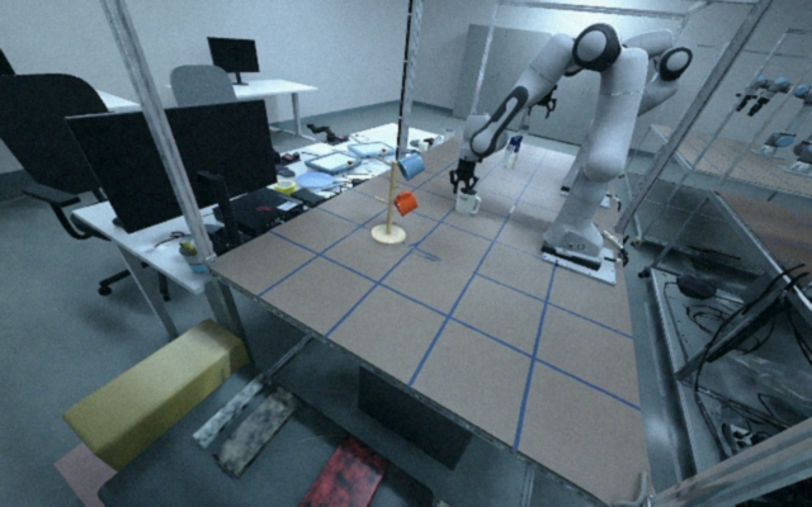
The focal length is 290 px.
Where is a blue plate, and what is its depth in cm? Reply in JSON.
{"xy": [319, 183], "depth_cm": 161.6}
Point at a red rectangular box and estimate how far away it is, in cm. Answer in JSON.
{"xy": [348, 486], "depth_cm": 79.4}
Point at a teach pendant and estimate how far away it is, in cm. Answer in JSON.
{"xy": [331, 161], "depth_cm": 179.7}
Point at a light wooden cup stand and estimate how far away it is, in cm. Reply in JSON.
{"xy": [391, 233], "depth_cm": 112.2}
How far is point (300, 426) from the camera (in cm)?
92.6
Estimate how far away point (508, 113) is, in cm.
98.1
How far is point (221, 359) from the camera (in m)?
0.98
